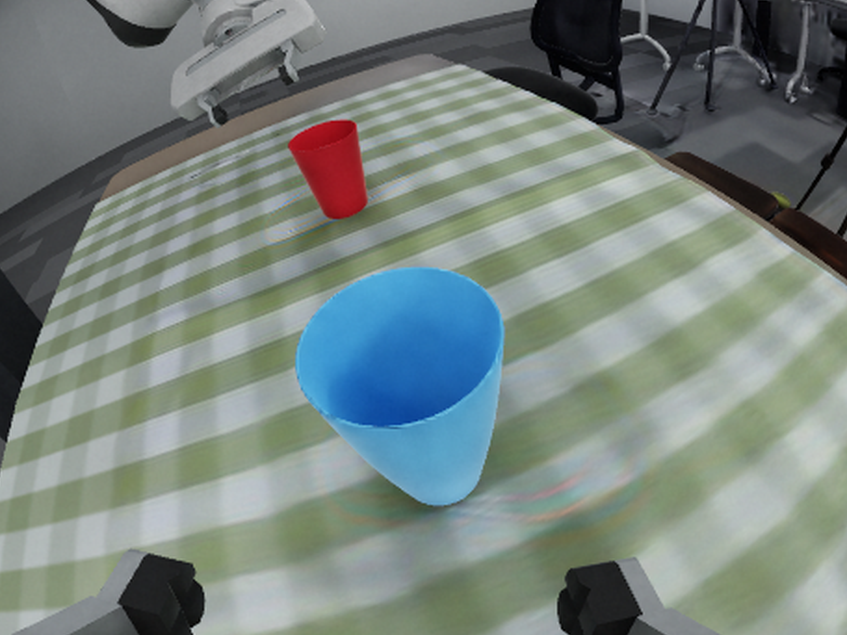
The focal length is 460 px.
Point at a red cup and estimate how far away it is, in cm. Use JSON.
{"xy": [338, 182], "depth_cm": 41.5}
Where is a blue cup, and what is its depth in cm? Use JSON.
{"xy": [377, 351], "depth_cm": 20.8}
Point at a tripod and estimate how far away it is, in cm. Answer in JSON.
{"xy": [829, 158], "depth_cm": 87.3}
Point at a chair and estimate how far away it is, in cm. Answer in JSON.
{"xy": [593, 34], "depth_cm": 124.8}
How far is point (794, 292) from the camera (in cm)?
25.0
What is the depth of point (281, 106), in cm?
82.7
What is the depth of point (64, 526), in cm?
23.1
